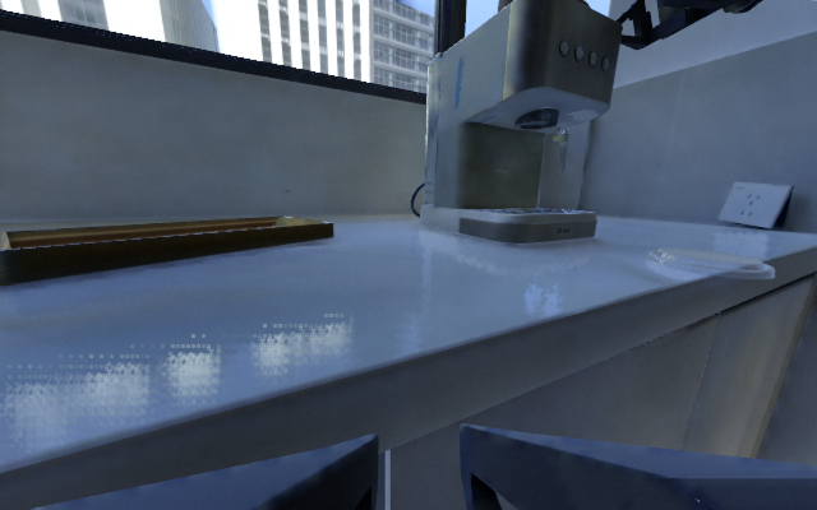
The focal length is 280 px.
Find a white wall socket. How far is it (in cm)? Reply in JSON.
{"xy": [760, 199], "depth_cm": 58.4}
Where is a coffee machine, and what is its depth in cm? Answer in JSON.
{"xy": [506, 87], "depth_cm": 33.9}
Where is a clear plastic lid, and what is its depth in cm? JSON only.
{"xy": [728, 265], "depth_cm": 24.3}
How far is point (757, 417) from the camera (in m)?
0.550
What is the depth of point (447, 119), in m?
0.449
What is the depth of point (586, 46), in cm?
33.9
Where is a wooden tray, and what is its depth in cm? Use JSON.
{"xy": [123, 247], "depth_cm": 23.1}
